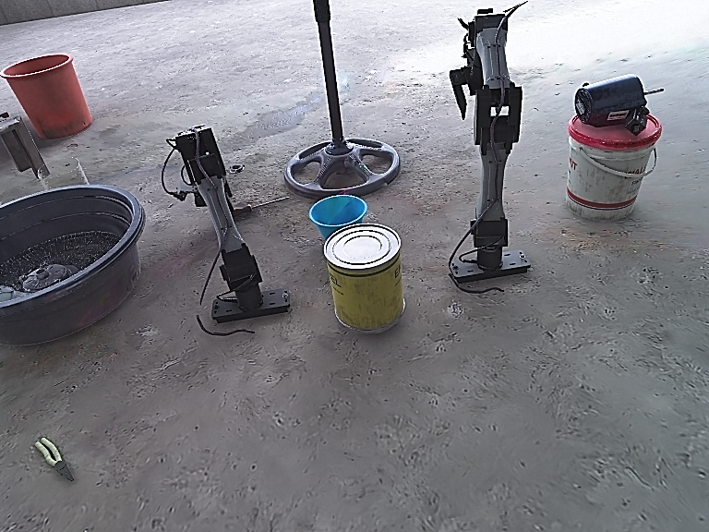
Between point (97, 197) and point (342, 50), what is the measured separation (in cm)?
191.6

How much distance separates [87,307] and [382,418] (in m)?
0.81

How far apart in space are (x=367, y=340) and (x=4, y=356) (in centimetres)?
92.0

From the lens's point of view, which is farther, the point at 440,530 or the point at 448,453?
the point at 448,453

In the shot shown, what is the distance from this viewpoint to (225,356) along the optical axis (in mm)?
1268

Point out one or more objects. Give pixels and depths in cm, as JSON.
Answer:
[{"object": "red tub", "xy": [69, 115], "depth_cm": 246.7}, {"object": "dark grey fan stand", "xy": [341, 153], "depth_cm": 184.6}]

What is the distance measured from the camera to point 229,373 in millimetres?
1223

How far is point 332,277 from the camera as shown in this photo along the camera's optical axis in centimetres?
119.3

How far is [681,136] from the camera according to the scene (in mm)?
1852

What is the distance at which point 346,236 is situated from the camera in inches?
48.47

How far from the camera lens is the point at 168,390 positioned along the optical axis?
120.5 centimetres

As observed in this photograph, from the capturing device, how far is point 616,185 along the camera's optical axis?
4.723 feet

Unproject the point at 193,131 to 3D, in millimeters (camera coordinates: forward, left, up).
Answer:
(1374, 411, 343)

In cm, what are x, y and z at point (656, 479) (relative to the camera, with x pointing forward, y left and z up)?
(92.0, -51.7, -36.5)

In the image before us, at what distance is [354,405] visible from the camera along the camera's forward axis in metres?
1.11

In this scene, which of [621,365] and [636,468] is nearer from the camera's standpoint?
[636,468]

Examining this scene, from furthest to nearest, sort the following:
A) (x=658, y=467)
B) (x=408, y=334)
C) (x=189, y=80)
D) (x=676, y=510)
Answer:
(x=189, y=80)
(x=408, y=334)
(x=658, y=467)
(x=676, y=510)

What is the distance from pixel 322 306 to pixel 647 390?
2.431ft
